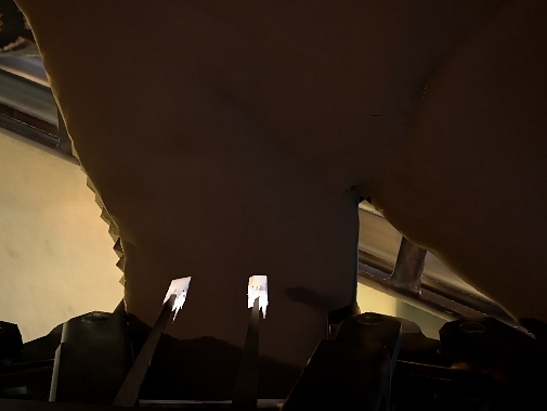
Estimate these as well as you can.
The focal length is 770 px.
The spot at (x=52, y=3) appears at a camera distance of 5.7 inches.
In camera coordinates, the spot at (x=208, y=311) has a depth of 5.9 inches.
From the viewpoint of this photo, the spot at (x=530, y=307) is 6.6 inches away.
From the lens, the spot at (x=322, y=219) is about 6.3 inches away.
Relative to the camera, the spot at (x=452, y=325) sits at a depth of 5.5 inches.
In this image, the depth of the spot at (x=411, y=369) is roughly 5.5 inches.
